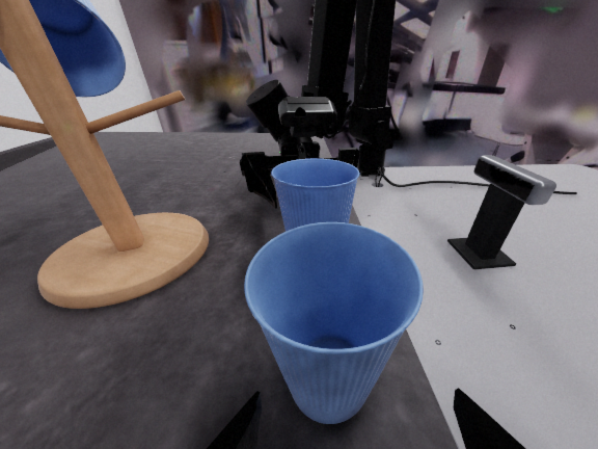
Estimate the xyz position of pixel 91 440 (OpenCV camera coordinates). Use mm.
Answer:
(-122, 131, 166)

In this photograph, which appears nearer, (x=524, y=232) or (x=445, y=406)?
(x=445, y=406)

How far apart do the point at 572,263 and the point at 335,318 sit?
1.093ft

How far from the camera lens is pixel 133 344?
218 millimetres

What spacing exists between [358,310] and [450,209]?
32.3 centimetres

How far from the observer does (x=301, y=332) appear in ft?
0.604

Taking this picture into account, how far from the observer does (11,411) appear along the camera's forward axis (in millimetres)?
186

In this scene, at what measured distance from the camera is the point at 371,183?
1.606 feet

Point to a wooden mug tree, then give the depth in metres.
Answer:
[179,243], 0.307 metres

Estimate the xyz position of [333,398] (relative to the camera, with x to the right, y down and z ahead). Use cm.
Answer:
(1.9, 8.7, 11.8)

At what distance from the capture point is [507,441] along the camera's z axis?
73 mm

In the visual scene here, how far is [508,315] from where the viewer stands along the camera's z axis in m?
0.207

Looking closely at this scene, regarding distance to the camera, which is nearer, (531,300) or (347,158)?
(531,300)

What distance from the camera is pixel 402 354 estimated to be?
18.4 cm

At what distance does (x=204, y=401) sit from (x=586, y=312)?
36.0 centimetres

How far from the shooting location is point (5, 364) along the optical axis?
215mm

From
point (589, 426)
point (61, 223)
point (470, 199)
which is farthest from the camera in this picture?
point (470, 199)

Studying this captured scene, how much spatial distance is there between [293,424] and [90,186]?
0.272m
